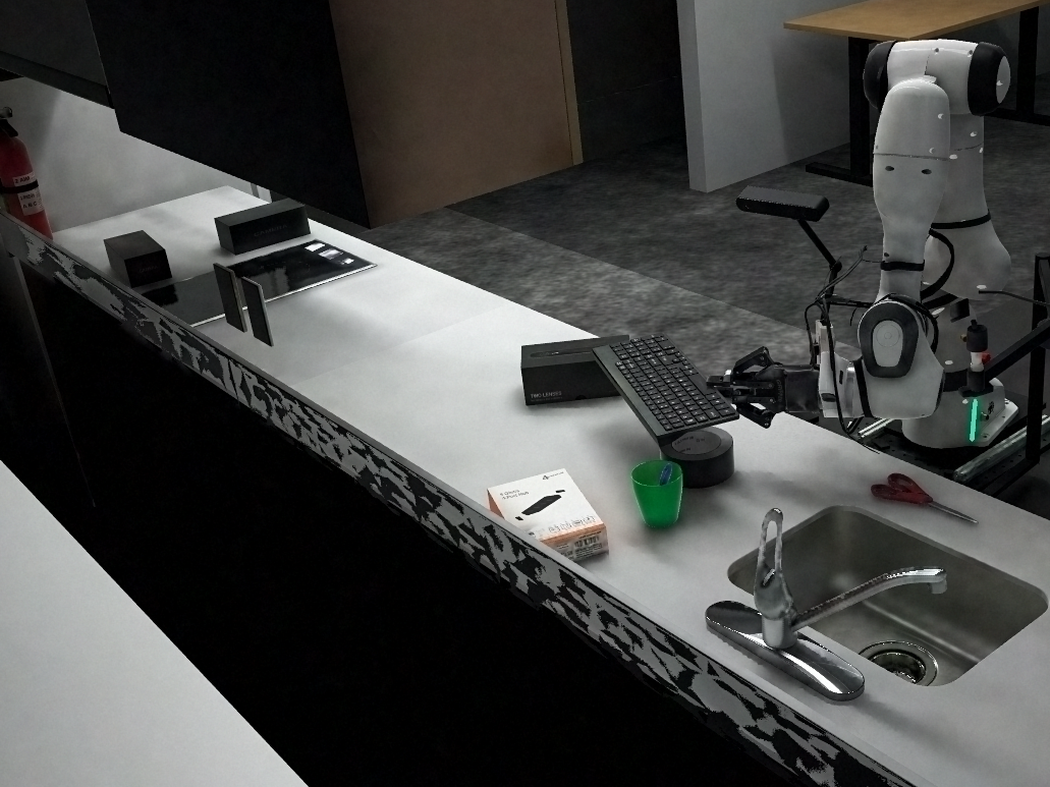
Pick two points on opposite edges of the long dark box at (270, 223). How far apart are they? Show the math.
Real span ≈ 22.3 cm
Opposite edges: (218, 238), (306, 214)
Apparent span = √((306 − 218)² + (238 − 214)²) = 91 px
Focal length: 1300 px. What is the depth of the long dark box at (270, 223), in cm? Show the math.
Depth = focal length × real span ÷ apparent span = 1300 × 22.3 ÷ 91 = 318.6 cm
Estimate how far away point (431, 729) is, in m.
2.355
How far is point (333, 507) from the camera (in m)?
2.344
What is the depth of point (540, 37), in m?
1.831
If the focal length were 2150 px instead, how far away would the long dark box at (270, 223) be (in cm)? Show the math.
Depth = focal length × real span ÷ apparent span = 2150 × 22.3 ÷ 91 = 526.9 cm
